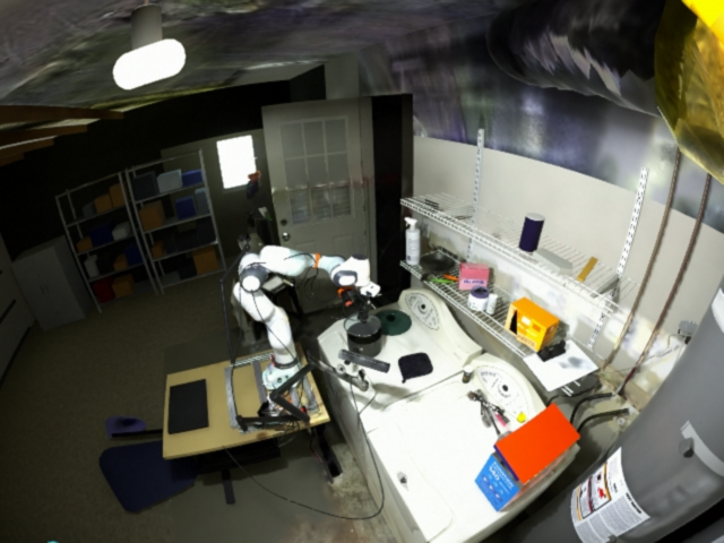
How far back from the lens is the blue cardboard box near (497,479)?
The blue cardboard box near (497,479) is at a depth of 0.82m.

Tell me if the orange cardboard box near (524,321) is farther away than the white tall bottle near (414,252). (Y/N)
N

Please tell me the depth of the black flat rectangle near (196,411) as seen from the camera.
The picture puts the black flat rectangle near (196,411) at a depth of 1.40m.

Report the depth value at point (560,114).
The picture puts point (560,114) at a depth of 0.99m.

